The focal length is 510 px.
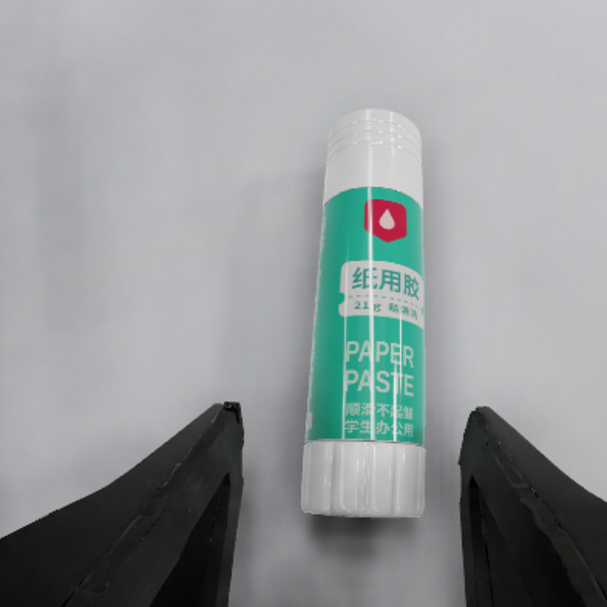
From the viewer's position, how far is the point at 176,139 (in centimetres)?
15.6

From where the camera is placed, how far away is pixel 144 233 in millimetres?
143

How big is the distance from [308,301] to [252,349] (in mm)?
19

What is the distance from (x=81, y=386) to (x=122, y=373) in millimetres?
13

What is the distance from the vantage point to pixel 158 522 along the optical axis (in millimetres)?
57

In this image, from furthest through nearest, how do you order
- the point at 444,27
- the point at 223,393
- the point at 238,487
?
1. the point at 444,27
2. the point at 223,393
3. the point at 238,487

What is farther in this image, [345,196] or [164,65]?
[164,65]

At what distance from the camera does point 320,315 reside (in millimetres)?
108

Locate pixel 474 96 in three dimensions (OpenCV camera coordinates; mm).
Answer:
(57, -69, 152)

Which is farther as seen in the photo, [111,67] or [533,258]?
[111,67]

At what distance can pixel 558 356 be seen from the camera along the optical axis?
0.384ft

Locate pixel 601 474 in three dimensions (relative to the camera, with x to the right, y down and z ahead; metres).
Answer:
(0.071, 0.044, 0.104)

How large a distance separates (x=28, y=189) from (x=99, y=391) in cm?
8.0

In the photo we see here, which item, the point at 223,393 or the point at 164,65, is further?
the point at 164,65

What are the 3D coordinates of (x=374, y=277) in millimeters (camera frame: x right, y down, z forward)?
(15, -5, 103)

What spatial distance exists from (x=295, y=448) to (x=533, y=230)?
0.087 m

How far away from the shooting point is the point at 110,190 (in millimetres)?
151

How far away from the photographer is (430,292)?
5.02 inches

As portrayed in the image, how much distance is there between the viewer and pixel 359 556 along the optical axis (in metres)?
0.105

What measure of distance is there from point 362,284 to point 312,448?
0.114 ft

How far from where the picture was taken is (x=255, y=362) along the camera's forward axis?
125 millimetres

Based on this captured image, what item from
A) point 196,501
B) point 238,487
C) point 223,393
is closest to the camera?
point 196,501

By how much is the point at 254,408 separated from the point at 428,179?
0.081 metres
